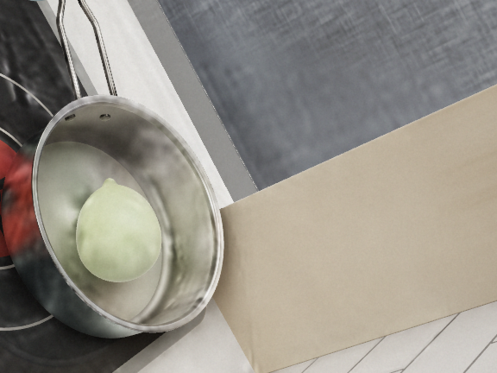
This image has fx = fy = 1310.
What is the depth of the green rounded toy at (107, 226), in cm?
51.3
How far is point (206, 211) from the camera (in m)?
0.55
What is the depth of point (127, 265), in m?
0.51
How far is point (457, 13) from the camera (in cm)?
60.1
